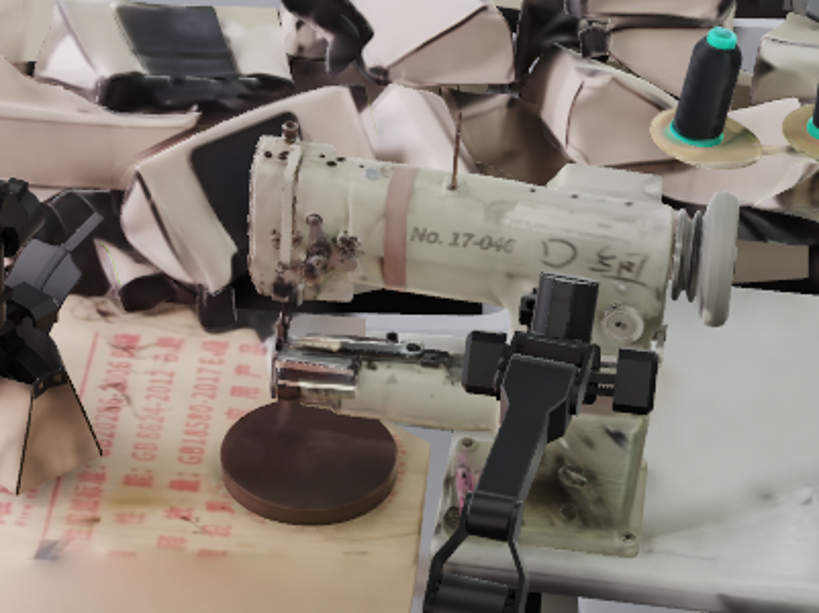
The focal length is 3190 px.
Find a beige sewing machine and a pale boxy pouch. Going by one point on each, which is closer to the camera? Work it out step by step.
Beige sewing machine: at (623, 219), depth ≈ 321.9 cm
Pale boxy pouch: at (407, 15), depth ≈ 391.0 cm
Compare the depths: 321.9 < 391.0
Answer: beige sewing machine
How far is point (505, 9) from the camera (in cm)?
413.4
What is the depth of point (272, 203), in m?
3.26
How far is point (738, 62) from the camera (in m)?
3.48
